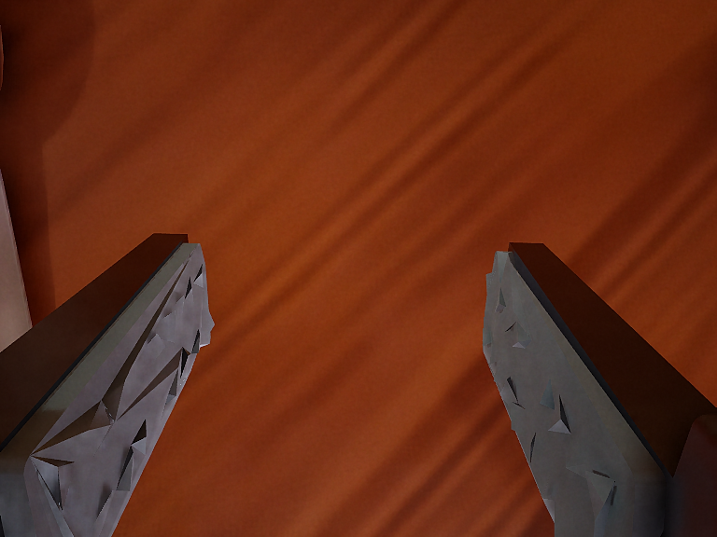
Input: how much do we shift the wrist sideways to center the fingers on the spot at pixel (206,240)
Give it in cm.
Output: 3.8 centimeters left
Input: how much do we shift the wrist sideways to center the fingers on the spot at pixel (625,186)
Give it in cm.
Output: 7.8 centimeters right
Input: how much do we shift the wrist sideways to center the fingers on the spot at pixel (323,224)
Give it in cm.
Output: 0.9 centimeters left
Input: Does the TCP fall short of the spot at pixel (206,240) after 3.4 centimeters along its heading? True or false?
Output: True
Input: Forward gap along the tool axis between gripper tips and the spot at pixel (625,186), in cm?
Output: 8.7 centimeters
